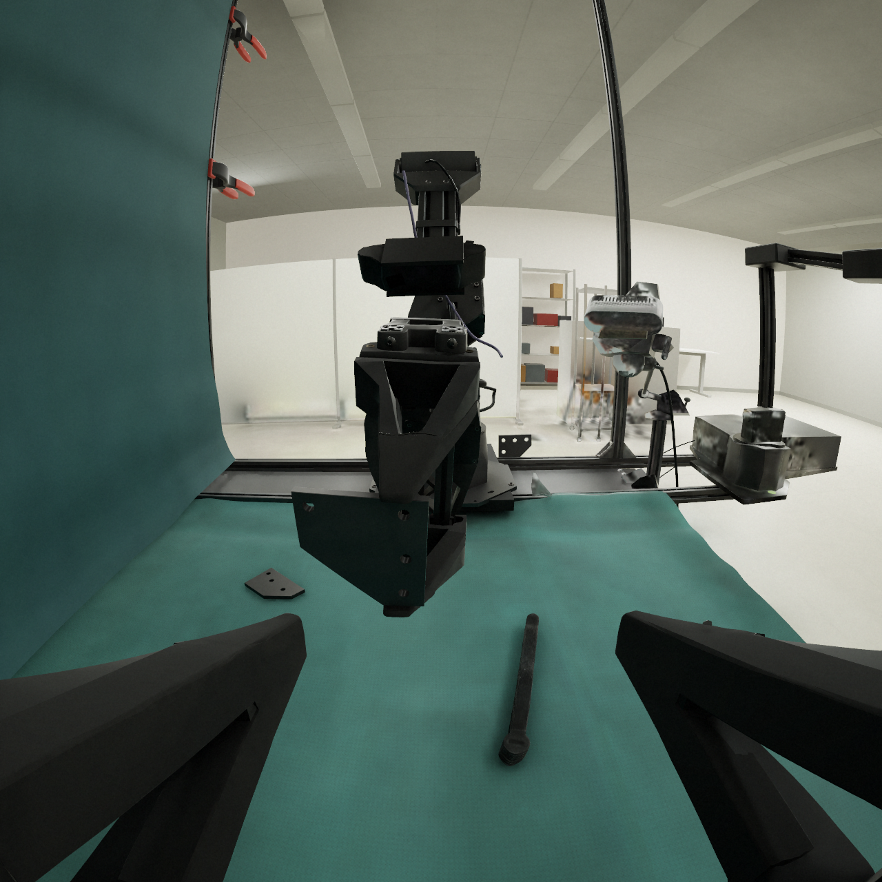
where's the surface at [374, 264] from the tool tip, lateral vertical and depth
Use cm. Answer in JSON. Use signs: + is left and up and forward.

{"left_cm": 5.1, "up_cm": 10.7, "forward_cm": 24.4}

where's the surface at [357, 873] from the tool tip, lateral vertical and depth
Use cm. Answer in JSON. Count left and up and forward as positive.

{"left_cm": 4.8, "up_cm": -19.4, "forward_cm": 2.4}

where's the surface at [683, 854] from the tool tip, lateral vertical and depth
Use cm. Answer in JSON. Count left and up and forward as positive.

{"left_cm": -12.6, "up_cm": -19.3, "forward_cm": 1.6}

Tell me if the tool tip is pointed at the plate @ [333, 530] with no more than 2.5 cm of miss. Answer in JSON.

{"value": false}

